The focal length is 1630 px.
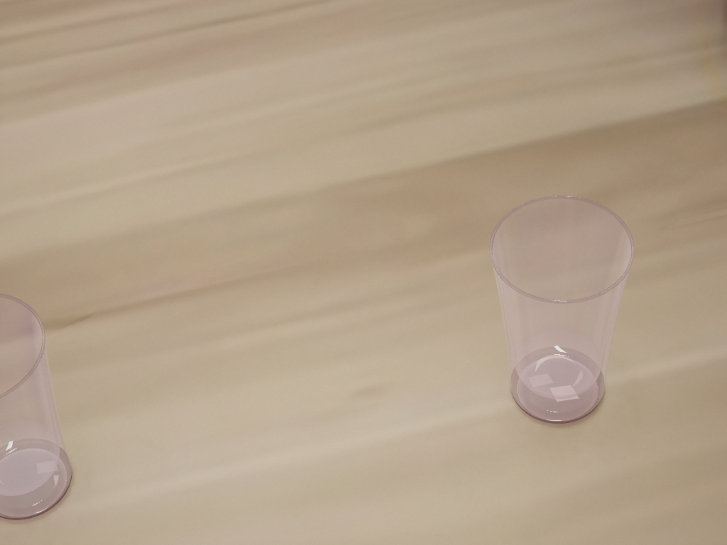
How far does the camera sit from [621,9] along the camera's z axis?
0.513m

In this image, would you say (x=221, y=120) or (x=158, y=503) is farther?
(x=221, y=120)

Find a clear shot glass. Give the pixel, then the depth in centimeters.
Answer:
(555, 323), 37.4 centimeters

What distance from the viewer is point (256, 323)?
1.441 feet

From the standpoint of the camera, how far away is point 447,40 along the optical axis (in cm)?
51.0

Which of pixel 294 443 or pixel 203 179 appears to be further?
pixel 203 179

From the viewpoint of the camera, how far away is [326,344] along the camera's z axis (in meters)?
0.433

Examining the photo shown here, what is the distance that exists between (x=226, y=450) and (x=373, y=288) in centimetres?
6.4

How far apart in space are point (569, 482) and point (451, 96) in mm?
143

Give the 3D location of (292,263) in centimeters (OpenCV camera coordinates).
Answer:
(-2.0, -0.2, 45.3)

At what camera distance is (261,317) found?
44.0cm

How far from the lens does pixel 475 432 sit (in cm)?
41.1

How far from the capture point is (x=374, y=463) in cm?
40.7

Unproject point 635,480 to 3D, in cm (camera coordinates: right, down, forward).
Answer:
(6.7, 5.1, 39.8)

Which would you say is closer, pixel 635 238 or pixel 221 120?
pixel 635 238

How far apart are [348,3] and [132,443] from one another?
0.178 metres

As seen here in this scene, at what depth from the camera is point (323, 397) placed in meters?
0.421
